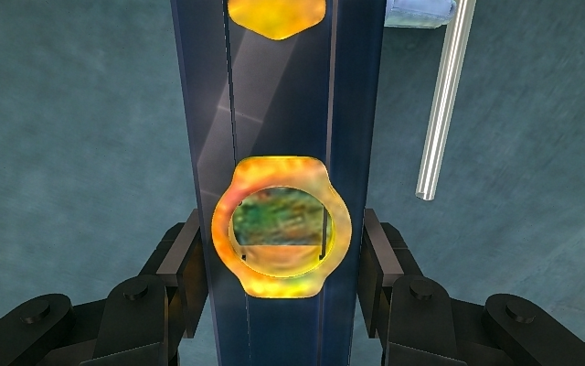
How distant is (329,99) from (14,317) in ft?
0.270

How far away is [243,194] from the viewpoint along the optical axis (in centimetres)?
8.9

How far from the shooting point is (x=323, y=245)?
0.317ft

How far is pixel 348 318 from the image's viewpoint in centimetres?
10.8

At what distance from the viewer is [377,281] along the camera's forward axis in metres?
0.081

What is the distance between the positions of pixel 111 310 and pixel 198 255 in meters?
0.029

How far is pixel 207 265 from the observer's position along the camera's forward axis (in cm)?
10.0

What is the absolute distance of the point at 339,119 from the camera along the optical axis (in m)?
0.082

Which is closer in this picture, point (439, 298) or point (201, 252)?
point (439, 298)

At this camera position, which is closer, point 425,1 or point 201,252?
point 201,252

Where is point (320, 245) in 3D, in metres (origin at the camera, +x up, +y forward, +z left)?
(-0.020, 0.102, -0.009)

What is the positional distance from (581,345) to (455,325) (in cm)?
2.1

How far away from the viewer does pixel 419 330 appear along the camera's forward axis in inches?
2.49

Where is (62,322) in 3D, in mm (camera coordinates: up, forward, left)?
(-28, 66, 47)

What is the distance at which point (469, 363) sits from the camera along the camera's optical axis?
0.226 ft
